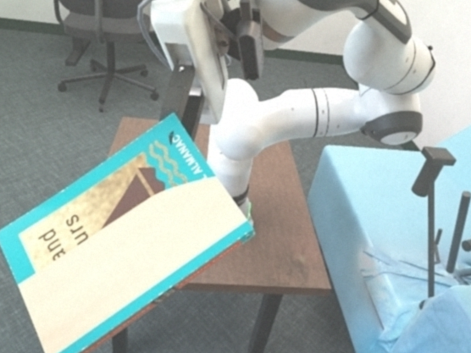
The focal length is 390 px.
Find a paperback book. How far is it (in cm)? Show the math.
Pixel: (143, 202)
Endpoints: (25, 304), (215, 175)
Apparent size = sqrt((215 - 25)^2 + (304 - 175)^2) = 230 px
Real size: about 19.6 cm
Depth = focal length * real size / apparent size = 390 * 19.6 / 230 = 33.2 cm
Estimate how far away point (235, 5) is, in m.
0.430
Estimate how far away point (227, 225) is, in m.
0.345
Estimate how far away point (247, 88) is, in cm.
90.0
